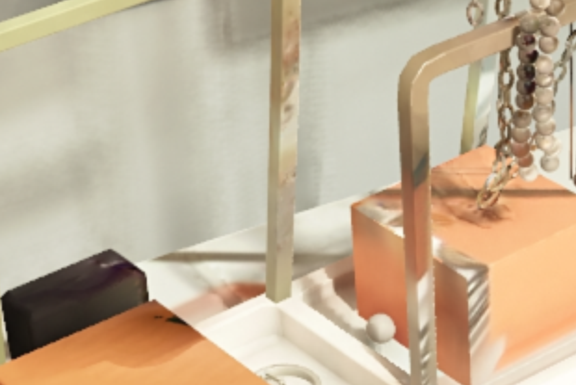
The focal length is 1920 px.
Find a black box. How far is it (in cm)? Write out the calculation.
Position in the image: (43, 317)
Edges: (5, 327), (141, 269)
Size in the image = sqrt((141 - 5)^2 + (327 - 269)^2) = 148 px
True size: about 3.7 cm
Distance = focal length * true size / size in the image = 1920 * 3.7 / 148 = 48.0 cm
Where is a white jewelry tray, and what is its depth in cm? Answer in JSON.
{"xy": [314, 330], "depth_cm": 53.3}
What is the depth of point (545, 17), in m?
0.462
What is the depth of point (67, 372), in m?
0.468
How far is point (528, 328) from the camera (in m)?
0.512
